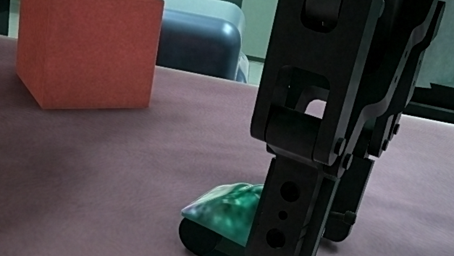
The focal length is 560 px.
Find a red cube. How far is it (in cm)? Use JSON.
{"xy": [64, 59], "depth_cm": 32.4}
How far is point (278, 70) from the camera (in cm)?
15.3
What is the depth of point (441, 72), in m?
0.518
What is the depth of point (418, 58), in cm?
20.8
